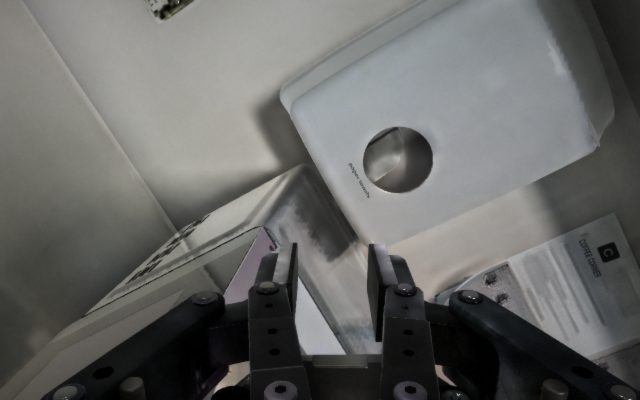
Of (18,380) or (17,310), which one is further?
(17,310)

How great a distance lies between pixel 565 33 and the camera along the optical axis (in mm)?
526

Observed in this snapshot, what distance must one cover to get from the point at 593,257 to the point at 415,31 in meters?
0.431

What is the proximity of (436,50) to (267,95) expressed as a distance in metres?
0.261

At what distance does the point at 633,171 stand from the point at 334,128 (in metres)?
0.424

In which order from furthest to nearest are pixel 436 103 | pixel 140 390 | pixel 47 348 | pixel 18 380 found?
pixel 436 103 → pixel 47 348 → pixel 18 380 → pixel 140 390

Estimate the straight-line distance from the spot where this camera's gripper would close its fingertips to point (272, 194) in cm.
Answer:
37.7

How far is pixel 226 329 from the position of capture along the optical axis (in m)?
0.144

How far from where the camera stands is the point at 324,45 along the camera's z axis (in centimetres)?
66.5

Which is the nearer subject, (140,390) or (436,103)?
(140,390)

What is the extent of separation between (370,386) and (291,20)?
0.618m

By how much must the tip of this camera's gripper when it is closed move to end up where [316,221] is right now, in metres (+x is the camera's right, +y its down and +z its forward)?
(-0.009, -0.002, 0.379)

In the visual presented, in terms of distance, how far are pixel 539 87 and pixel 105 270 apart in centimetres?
54.0

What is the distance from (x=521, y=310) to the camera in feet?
2.450

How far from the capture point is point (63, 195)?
0.597 metres

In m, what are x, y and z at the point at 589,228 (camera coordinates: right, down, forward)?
(0.382, 0.040, 0.697)

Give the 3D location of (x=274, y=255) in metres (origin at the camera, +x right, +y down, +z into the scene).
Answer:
(-0.018, 0.021, 0.190)

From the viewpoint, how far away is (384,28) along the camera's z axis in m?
0.608

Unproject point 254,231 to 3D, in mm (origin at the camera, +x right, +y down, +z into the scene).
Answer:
(-57, 27, 426)

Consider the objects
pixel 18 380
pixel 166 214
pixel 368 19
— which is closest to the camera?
pixel 18 380

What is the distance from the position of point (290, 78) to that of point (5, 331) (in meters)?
0.446

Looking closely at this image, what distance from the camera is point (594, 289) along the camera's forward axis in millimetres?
724

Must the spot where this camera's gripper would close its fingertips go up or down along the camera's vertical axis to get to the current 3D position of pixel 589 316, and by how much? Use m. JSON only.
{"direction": "down", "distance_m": 0.148}

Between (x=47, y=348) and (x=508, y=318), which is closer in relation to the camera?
(x=508, y=318)

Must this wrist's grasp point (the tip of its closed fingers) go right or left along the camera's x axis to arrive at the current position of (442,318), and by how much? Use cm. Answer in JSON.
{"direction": "right", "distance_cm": 3.2}

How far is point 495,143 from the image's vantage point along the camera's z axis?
1.775ft

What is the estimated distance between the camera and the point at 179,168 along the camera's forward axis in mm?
744
